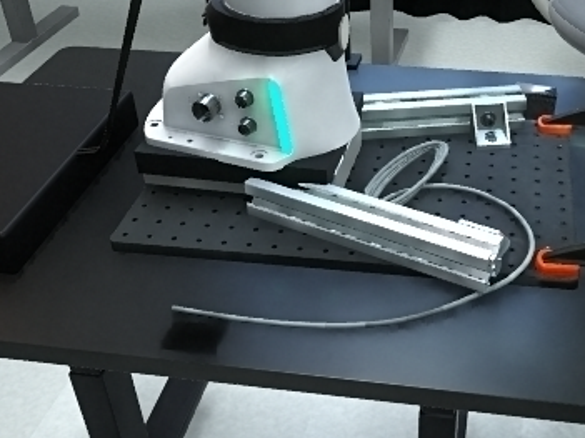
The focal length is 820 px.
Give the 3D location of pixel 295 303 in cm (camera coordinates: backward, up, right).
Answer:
(-74.9, -7.7, 0.3)

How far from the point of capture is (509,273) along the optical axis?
0.741 m

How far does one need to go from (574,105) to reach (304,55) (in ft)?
1.391

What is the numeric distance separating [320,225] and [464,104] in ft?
0.834

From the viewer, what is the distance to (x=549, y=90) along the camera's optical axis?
981mm

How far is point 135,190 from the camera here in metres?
0.926

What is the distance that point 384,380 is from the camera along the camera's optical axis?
0.662 m

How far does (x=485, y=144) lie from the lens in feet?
3.029

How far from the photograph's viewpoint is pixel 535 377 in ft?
2.134

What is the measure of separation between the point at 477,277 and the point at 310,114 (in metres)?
0.229

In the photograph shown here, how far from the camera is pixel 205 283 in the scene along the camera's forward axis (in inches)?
30.83

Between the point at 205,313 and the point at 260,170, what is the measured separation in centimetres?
16.2

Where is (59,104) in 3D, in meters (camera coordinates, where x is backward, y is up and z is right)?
(-0.995, 0.133, -0.268)

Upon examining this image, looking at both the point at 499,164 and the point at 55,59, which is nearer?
the point at 499,164

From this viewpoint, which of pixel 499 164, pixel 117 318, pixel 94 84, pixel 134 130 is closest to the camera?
pixel 117 318

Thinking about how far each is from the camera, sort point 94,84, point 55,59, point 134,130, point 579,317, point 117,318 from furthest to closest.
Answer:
point 55,59 → point 94,84 → point 134,130 → point 117,318 → point 579,317

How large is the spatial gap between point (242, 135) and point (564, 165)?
35.4 centimetres

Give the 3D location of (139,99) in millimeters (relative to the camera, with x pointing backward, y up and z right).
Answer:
(-1109, 156, -198)

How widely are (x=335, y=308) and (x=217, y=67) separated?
0.854 ft

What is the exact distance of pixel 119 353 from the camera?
0.715 m

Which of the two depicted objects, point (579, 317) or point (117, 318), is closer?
point (579, 317)

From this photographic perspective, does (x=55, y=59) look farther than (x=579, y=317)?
Yes

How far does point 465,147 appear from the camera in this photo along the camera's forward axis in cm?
93.1
